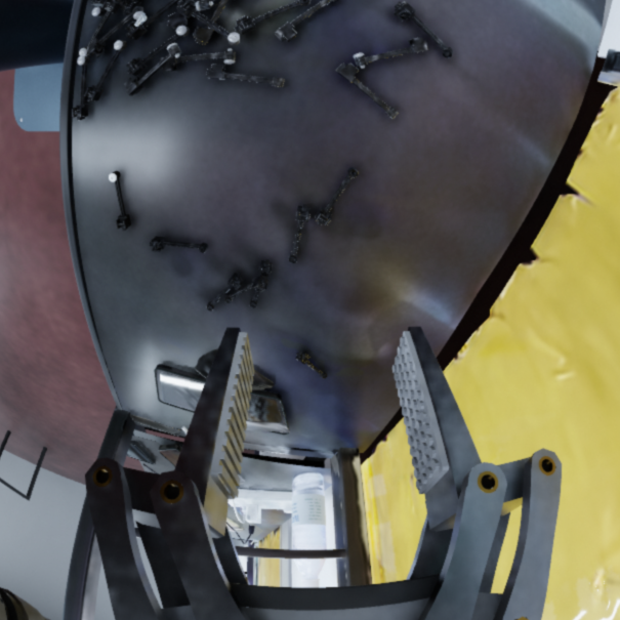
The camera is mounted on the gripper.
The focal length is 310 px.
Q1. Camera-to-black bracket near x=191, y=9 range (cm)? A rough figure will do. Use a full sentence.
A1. The distance between the lens and the black bracket near x=191, y=9 is 12 cm.

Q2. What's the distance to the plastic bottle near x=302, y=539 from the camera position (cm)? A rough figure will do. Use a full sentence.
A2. The plastic bottle near x=302, y=539 lies at roughly 46 cm from the camera.

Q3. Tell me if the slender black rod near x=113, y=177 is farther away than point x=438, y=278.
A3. nope

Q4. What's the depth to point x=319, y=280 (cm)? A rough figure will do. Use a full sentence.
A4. The range from the camera to point x=319, y=280 is 27 cm.

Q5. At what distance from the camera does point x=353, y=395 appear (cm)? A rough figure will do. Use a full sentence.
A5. In this image, the depth of point x=353, y=395 is roughly 39 cm.

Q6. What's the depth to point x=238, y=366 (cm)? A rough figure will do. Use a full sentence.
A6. In camera coordinates, point x=238, y=366 has a depth of 10 cm.

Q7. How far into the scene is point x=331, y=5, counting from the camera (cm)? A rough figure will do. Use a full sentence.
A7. Point x=331, y=5 has a depth from the camera of 13 cm.

